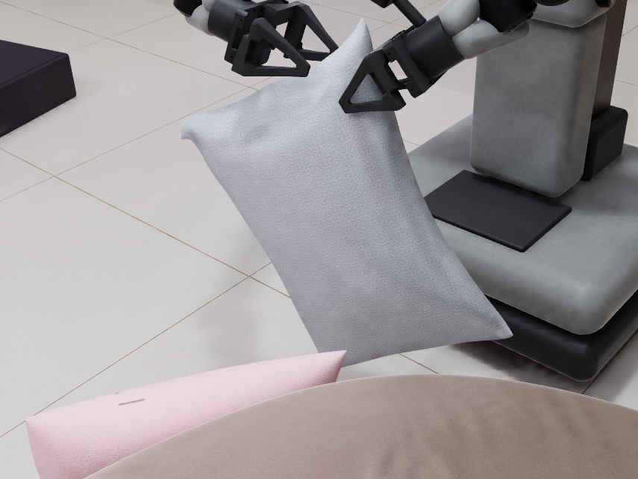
The depth of the grey pillow at x=389, y=253 is 105.2 cm.
Seen from the camera, the spot at x=421, y=355 lies at a depth of 138.8 cm.
In this image, the spot at x=598, y=288 is behind the spot at x=299, y=101 by roughly 19.1 cm.
From where the picture was taken, the spot at x=21, y=338 is about 145.6 cm away.
